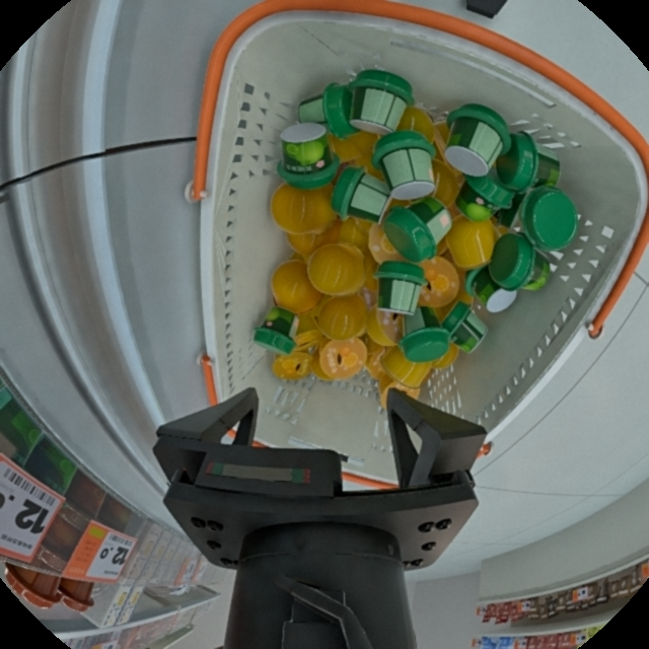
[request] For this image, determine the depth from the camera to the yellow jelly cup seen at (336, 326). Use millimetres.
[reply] approx. 335 millimetres
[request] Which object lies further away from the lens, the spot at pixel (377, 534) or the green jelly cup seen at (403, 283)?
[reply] the green jelly cup seen at (403, 283)
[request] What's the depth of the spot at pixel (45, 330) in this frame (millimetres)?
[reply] approx. 100 millimetres
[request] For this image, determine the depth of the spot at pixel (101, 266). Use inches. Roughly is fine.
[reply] approx. 5 inches
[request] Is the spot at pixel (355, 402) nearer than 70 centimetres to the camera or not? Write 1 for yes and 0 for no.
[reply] 1
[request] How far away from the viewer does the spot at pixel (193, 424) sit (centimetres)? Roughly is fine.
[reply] approx. 10 centimetres
